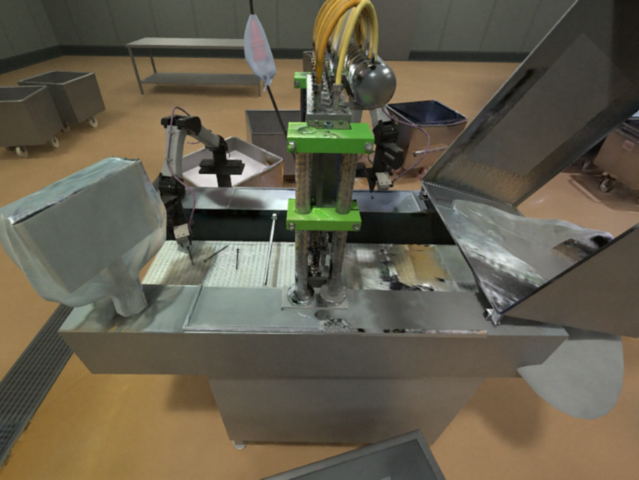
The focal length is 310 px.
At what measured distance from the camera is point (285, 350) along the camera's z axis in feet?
2.914

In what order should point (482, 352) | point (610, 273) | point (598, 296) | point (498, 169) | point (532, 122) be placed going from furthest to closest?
point (498, 169)
point (532, 122)
point (482, 352)
point (598, 296)
point (610, 273)

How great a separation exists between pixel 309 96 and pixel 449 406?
45.76 inches

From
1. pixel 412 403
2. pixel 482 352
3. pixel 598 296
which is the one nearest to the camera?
pixel 598 296

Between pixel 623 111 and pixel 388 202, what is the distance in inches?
34.79

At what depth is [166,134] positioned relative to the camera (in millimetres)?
1077

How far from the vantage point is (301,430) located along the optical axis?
131.1 cm

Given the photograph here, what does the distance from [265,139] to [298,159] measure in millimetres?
2504

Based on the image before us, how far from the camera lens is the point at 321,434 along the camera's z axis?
1.341 m

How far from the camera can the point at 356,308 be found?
3.024 feet

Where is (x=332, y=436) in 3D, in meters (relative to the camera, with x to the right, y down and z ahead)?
(0.048, 0.851, 1.359)

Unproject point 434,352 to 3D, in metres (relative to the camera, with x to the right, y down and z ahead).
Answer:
(0.324, 0.324, 0.925)

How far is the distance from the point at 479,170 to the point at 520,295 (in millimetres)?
630

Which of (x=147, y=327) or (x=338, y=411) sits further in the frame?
(x=338, y=411)

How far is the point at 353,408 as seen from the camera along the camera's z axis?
1177mm

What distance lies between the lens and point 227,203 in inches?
51.18

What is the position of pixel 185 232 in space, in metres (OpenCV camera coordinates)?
(-0.511, -0.028, 1.141)

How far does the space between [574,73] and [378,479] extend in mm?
1696

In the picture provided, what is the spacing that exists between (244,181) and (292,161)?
1.166m

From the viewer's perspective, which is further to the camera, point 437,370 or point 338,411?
point 338,411

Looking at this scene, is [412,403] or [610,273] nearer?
[610,273]

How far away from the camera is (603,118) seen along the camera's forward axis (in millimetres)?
1246

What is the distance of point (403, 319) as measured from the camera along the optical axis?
90.0 centimetres
